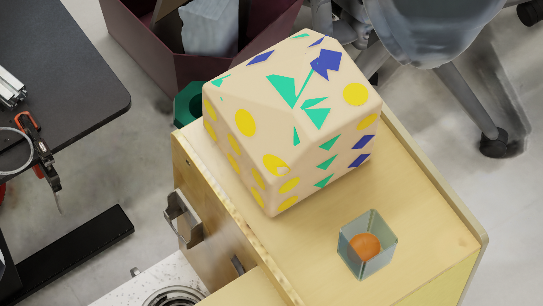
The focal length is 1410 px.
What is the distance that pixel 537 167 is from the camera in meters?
3.134

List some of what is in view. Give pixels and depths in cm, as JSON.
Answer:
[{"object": "patterned cube", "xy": [315, 133], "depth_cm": 183.0}, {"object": "glass", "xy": [367, 268], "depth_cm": 189.5}]

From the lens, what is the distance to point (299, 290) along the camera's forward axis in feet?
6.323

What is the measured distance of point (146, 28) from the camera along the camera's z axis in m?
2.953

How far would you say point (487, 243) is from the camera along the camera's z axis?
1.965 metres

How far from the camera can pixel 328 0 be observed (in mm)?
2621

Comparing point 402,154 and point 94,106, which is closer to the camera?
point 402,154

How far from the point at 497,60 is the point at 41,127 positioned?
1.280 meters

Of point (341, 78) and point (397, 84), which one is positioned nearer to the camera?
point (341, 78)

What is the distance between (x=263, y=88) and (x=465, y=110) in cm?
128.5

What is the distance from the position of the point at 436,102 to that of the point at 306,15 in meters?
0.367

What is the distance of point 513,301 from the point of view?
9.836 ft

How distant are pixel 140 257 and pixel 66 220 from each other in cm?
18.2

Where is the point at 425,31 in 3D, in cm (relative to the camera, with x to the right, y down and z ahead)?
(28.9, -22.8, 264.8)

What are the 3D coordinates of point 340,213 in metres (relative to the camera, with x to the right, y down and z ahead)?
(0.097, 0.085, 1.978)

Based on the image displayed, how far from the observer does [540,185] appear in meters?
3.116

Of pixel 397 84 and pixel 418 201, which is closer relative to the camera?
pixel 418 201

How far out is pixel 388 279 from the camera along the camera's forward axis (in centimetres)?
193.8
